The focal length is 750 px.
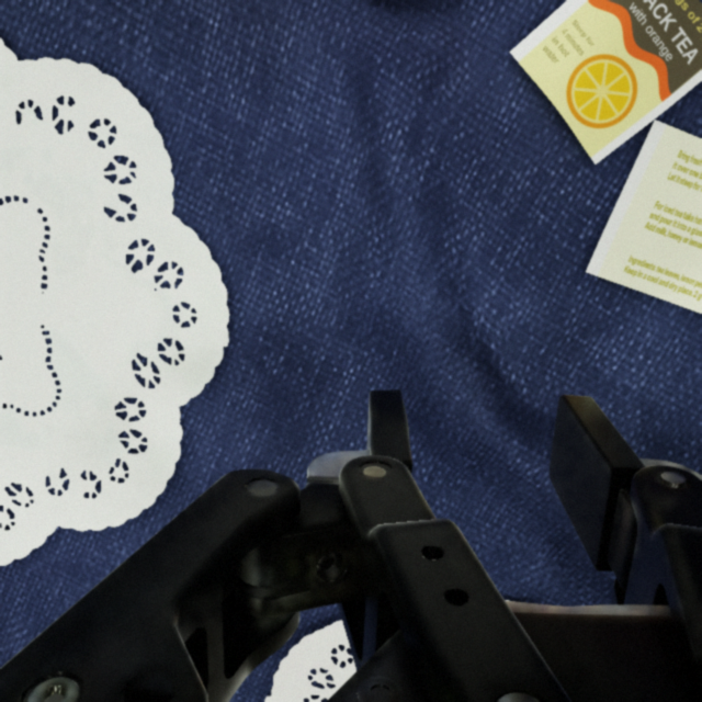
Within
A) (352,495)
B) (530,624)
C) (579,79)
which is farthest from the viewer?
(579,79)

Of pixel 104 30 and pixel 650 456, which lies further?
pixel 650 456

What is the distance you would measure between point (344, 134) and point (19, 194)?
0.143m

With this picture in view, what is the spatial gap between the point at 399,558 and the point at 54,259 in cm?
27.8

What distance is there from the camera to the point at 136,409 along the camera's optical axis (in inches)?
13.48

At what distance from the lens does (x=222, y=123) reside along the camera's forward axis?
12.20 inches

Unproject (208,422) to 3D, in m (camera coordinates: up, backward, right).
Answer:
(-0.033, -0.344, -0.066)

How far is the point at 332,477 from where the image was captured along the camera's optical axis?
13.5cm

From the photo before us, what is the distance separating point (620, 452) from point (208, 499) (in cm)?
7.8

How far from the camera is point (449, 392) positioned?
321 mm

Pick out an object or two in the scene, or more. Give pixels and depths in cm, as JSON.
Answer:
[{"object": "white doily", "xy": [89, 318], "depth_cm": 33.3}]

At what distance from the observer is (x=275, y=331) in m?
0.330

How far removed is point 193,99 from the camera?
1.012 ft

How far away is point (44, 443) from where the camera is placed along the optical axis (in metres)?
0.351

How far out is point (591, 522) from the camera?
0.473ft

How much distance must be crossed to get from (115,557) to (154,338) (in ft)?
0.377

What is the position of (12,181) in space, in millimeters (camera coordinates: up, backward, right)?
(73, -320, -145)

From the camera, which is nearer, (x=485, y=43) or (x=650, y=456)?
(x=485, y=43)
